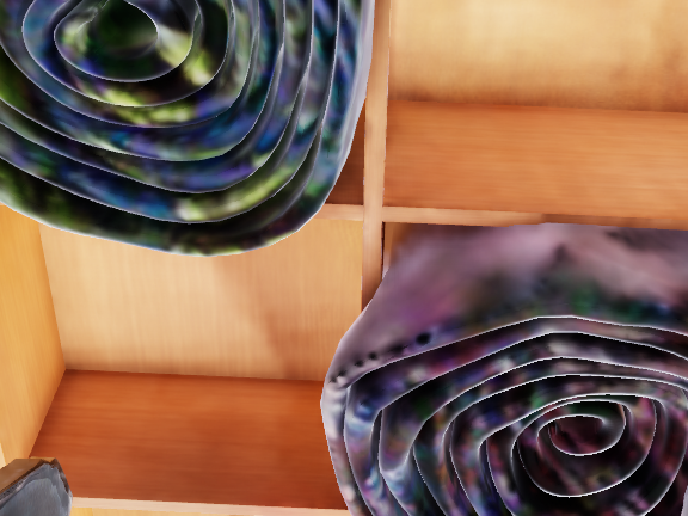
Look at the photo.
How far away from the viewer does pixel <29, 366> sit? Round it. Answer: 25 cm.
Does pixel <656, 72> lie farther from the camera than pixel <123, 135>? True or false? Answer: True.
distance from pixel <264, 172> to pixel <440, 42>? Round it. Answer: 6 cm.
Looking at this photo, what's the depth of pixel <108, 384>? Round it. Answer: 27 cm.
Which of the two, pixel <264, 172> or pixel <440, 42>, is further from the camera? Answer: Pixel <440, 42>.
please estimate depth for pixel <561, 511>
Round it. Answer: 20 cm.
